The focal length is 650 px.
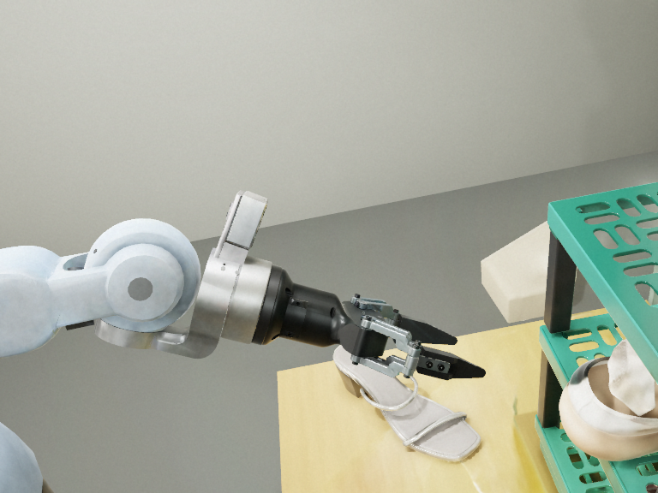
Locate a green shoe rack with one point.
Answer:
[559, 369]

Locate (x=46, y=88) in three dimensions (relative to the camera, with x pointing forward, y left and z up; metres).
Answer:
(1.848, 0.807, 0.452)

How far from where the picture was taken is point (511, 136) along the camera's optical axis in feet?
6.836

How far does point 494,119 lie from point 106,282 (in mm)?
1745

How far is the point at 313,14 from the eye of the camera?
1792 millimetres

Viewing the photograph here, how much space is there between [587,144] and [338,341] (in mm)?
1842

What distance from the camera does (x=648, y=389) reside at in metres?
0.603

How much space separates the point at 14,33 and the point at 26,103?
204 millimetres

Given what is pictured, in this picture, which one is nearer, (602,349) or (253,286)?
(253,286)

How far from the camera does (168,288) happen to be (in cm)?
51.1

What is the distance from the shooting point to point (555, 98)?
2018 millimetres

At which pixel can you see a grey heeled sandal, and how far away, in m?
(456, 443), 0.962 m

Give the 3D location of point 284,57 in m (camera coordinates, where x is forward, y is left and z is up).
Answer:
(1.859, 0.129, 0.543)

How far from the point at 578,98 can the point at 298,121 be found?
88.1 cm

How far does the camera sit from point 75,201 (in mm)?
2078

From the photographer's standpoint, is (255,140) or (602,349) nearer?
(602,349)

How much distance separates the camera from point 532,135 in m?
2.089

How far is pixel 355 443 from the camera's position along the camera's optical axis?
1.006 metres

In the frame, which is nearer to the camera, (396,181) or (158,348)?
(158,348)
